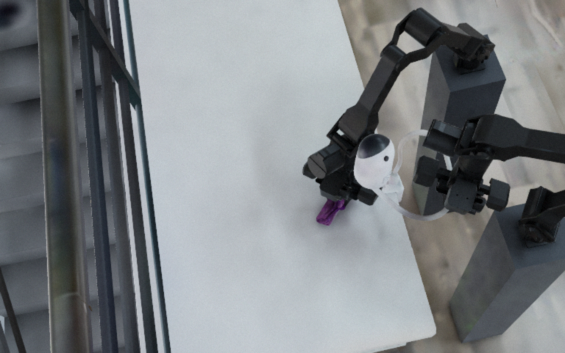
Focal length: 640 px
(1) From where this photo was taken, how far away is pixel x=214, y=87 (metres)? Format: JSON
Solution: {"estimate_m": 1.78}
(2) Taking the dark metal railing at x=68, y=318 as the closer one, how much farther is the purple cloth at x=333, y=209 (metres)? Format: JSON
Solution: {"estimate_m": 0.26}
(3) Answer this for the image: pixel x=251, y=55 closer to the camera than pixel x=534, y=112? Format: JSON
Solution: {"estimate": true}
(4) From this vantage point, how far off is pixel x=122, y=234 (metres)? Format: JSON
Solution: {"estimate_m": 1.81}
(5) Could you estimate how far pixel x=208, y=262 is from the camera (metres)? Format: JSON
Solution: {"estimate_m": 1.57}
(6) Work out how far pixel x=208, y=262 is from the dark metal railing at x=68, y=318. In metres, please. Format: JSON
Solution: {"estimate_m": 0.38}
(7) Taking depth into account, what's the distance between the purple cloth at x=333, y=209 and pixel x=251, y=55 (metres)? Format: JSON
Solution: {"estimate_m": 0.54}
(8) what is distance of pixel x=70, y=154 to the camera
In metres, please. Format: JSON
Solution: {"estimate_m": 1.45}
